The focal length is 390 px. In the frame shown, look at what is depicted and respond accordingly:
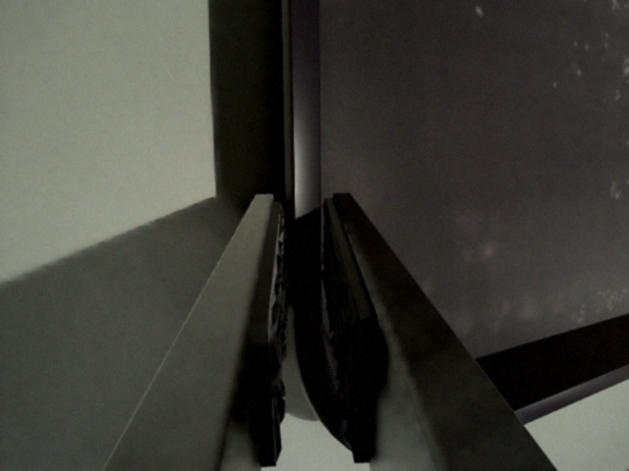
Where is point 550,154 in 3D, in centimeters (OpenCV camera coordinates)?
(9.2, -3.1, 15.1)

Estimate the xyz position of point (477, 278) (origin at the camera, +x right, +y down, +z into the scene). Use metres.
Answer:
(0.058, 0.015, 0.139)

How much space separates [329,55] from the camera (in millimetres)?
104

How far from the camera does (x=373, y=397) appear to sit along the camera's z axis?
0.045 metres

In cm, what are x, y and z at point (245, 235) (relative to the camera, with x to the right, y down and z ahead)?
(-1.1, 0.0, 6.4)

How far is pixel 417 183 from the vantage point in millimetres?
122

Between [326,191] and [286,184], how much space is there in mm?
26

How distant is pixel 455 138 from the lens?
127 mm

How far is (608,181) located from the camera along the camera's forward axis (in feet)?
0.562

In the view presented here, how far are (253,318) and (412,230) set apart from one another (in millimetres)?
90

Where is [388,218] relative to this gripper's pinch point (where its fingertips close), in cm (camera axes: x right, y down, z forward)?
(2.5, -0.7, 2.5)

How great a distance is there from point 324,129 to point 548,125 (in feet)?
0.320

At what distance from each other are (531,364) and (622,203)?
9.3 centimetres

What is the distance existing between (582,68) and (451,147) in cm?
7.7

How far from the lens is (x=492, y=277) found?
0.469 feet

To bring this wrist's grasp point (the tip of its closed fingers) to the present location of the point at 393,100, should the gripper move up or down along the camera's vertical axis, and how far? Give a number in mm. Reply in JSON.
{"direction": "up", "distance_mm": 41}

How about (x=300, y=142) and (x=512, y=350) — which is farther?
(x=512, y=350)

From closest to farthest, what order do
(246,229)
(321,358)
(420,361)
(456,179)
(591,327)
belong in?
(420,361) → (246,229) → (321,358) → (456,179) → (591,327)

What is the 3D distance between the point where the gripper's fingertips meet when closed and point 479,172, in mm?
75

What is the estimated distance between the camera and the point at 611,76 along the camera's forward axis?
0.538 feet

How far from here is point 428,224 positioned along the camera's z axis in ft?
0.413

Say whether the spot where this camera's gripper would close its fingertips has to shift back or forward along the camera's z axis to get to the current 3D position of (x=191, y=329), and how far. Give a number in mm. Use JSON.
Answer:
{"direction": "back", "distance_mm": 54}

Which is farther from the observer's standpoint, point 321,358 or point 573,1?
point 573,1

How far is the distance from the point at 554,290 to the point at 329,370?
0.120 m

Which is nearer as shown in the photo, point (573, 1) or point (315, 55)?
point (315, 55)

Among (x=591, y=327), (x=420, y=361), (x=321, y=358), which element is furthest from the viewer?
(x=591, y=327)

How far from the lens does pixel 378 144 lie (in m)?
0.114
